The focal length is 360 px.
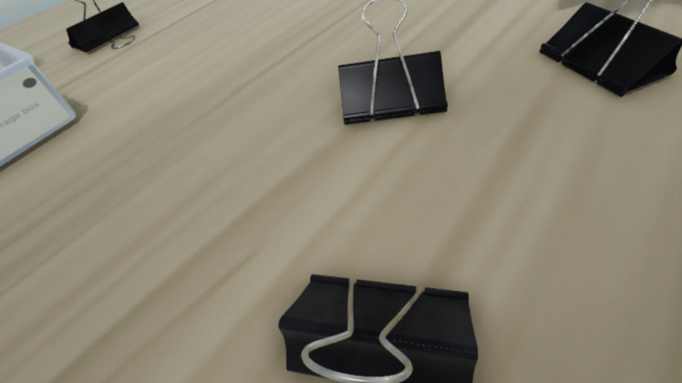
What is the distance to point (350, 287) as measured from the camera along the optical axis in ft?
0.355

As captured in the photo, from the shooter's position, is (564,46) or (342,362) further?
(564,46)

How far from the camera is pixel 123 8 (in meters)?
0.300

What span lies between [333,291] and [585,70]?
160 millimetres

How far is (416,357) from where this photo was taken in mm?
89

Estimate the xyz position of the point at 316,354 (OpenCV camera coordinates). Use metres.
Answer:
(-0.007, 0.045, 0.099)

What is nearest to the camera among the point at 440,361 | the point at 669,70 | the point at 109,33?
the point at 440,361

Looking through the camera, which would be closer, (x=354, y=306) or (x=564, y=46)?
(x=354, y=306)

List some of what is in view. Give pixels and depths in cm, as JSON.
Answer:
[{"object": "black binder clip", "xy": [635, 59], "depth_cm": 16.0}]

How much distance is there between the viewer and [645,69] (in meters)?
0.156

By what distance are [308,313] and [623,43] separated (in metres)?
0.181

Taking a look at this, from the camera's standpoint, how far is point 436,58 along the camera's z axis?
0.565 ft

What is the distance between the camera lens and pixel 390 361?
3.65 inches

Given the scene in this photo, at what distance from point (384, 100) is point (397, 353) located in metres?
0.129

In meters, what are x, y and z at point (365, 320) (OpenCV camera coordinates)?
(0.006, 0.034, 0.095)

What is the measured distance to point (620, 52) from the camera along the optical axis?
0.165 m

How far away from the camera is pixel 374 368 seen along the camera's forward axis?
95 mm
